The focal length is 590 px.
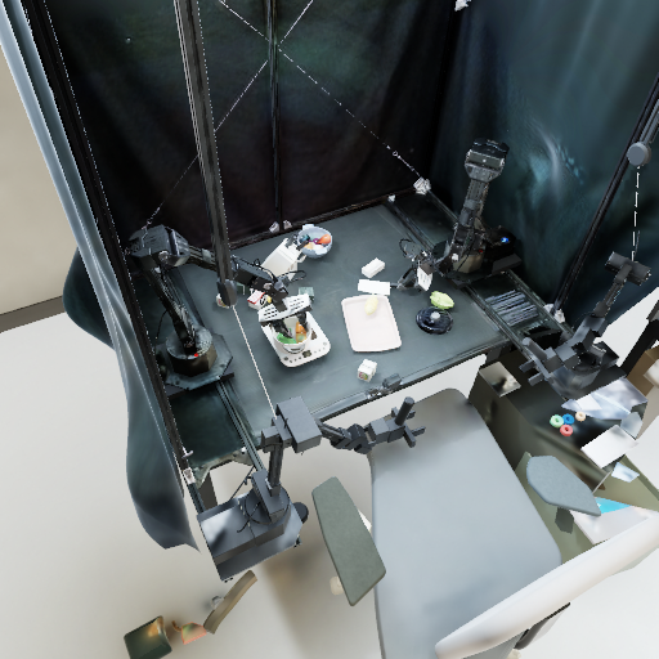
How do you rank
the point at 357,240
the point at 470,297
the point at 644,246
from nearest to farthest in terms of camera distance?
the point at 644,246, the point at 470,297, the point at 357,240

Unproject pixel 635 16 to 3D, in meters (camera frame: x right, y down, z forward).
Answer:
(0.678, -0.695, 1.301)

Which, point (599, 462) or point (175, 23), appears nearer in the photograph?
point (175, 23)

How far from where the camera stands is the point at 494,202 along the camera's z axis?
6.559 feet

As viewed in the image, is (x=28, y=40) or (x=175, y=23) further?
(x=175, y=23)

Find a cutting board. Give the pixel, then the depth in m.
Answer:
(366, 331), 1.786 m

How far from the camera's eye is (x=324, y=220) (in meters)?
2.129

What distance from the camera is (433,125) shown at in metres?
2.059

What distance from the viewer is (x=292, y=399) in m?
1.139

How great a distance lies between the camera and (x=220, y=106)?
1657mm

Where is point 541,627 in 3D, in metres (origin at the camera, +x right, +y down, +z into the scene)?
(0.474, 0.667, 1.312)

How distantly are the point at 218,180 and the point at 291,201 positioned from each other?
127.7 centimetres

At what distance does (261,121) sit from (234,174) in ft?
0.608

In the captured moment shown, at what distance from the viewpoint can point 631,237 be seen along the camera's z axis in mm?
1554

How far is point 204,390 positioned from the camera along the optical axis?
1.630 meters

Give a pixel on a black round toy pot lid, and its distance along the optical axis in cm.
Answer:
(440, 321), 180.7 cm

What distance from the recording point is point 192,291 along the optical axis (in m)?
1.878

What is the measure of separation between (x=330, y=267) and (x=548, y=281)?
2.332 ft

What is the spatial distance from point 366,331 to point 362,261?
12.41 inches
